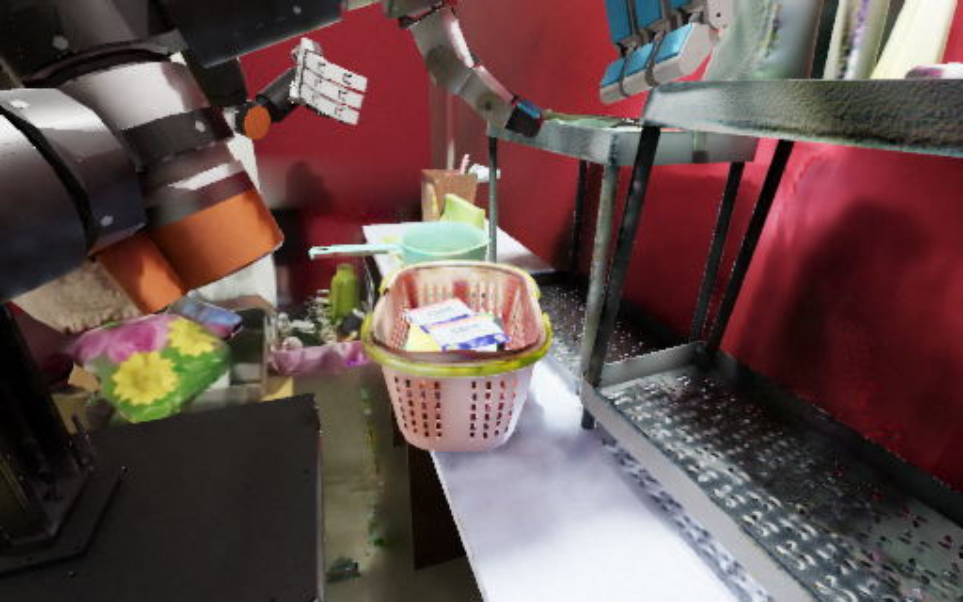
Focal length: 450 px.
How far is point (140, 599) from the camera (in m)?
0.644
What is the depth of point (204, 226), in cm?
22.5
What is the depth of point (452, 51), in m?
0.319
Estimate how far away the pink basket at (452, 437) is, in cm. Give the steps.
Physical size ≈ 16.6 cm
Opposite edges: (367, 355), (544, 355)
Apparent size = 544 − 367 = 177 px
Distance from the camera = focal length × physical size / apparent size = 450 × 16.6 / 177 = 42.2 cm
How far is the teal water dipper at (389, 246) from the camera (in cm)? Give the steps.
Physical size ≈ 28.9 cm
Opposite edges: (310, 252), (488, 239)
Apparent size = √((488 − 310)² + (252 − 239)²) = 178 px
Distance from the camera = focal length × physical size / apparent size = 450 × 28.9 / 178 = 73.1 cm
